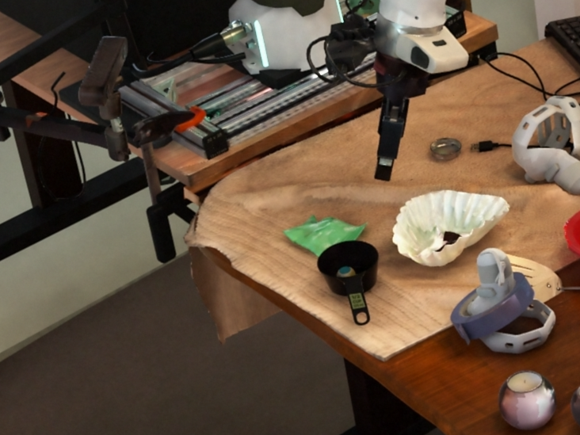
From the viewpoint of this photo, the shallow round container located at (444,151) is 3.29 m away.
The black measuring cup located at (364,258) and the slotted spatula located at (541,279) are 0.24 m apart.
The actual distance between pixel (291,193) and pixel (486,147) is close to 0.29 m.
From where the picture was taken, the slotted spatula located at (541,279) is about 2.96 m away.
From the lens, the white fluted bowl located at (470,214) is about 3.10 m away.
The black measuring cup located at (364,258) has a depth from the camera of 3.05 m.
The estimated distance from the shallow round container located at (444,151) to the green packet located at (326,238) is 0.27 m.
